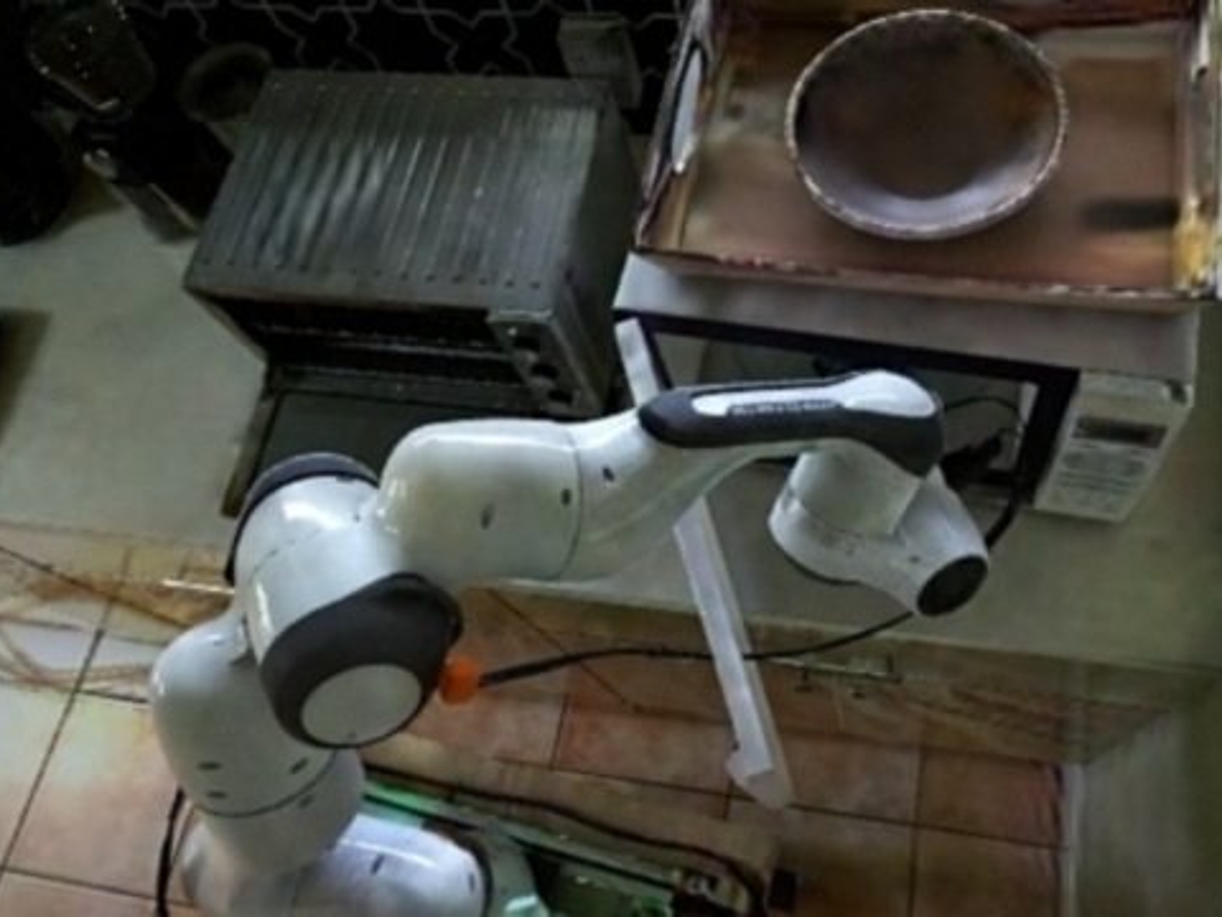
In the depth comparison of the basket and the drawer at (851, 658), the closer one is the basket.
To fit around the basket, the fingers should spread 251 millimetres.
